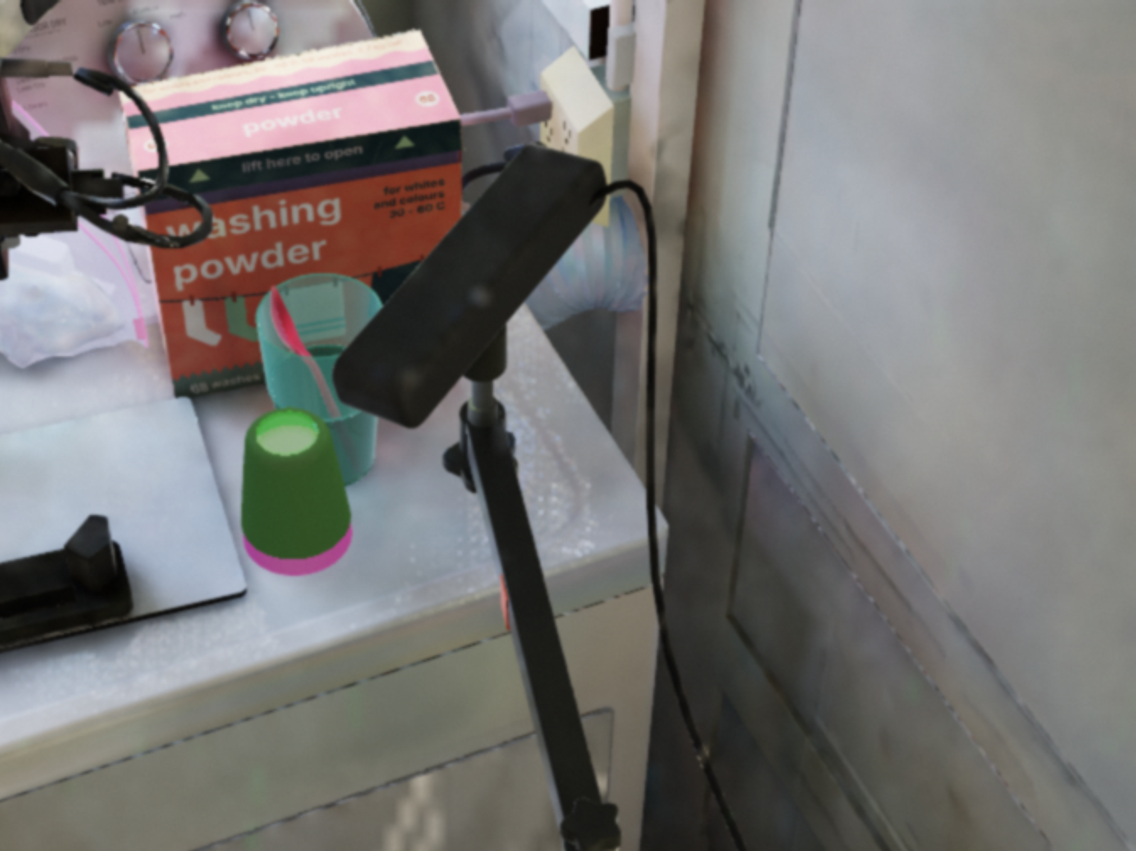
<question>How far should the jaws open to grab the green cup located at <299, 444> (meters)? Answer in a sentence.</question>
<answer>Side to side, the width of the green cup located at <299, 444> is about 0.07 metres.</answer>
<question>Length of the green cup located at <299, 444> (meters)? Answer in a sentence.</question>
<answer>Physically, the green cup located at <299, 444> is about 0.10 metres in length.</answer>
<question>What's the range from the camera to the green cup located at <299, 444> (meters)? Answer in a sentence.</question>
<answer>The camera sees the green cup located at <299, 444> at a depth of 1.36 metres.</answer>
